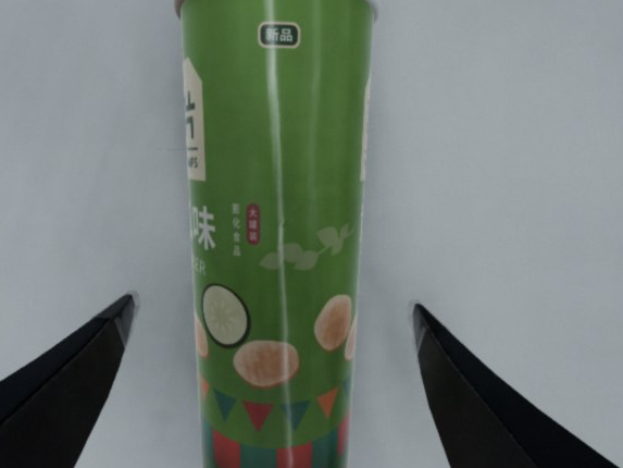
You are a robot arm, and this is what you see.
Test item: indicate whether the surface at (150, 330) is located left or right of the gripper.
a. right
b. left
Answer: b
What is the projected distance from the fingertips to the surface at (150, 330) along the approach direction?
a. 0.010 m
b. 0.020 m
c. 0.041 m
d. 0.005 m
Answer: c
